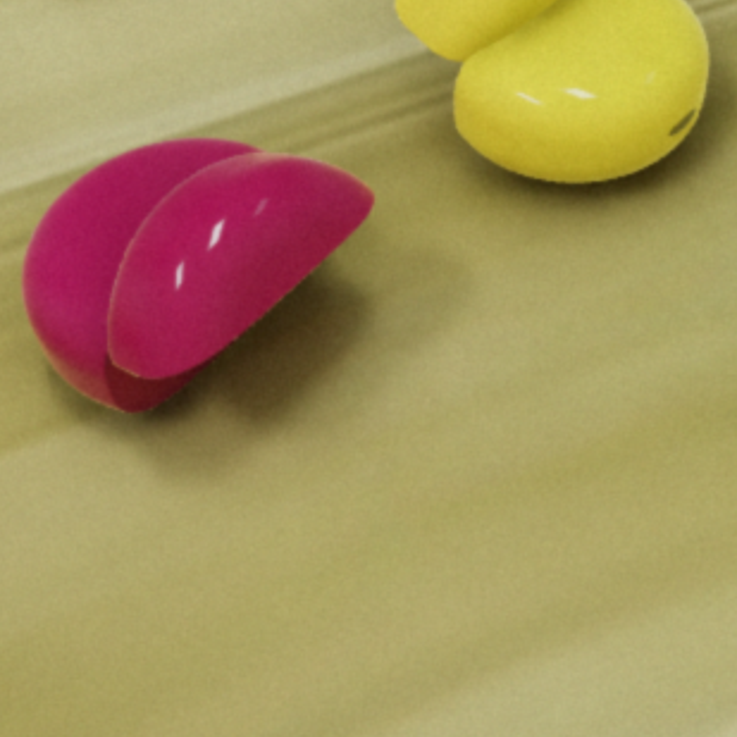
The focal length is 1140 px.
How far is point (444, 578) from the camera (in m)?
0.159
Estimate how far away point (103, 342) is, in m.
0.164
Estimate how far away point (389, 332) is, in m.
0.189
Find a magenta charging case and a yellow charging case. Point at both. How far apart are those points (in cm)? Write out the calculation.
Magenta charging case: pixel (189, 211), depth ≈ 15.5 cm
Yellow charging case: pixel (549, 72), depth ≈ 19.6 cm
Offset across the image ≈ 5.9 cm
Depth offset = 19.6 - 15.5 = 4.1 cm
Distance = √(offset across the image² + depth offset²) = √(5.9² + 4.1²) = 7.2 cm
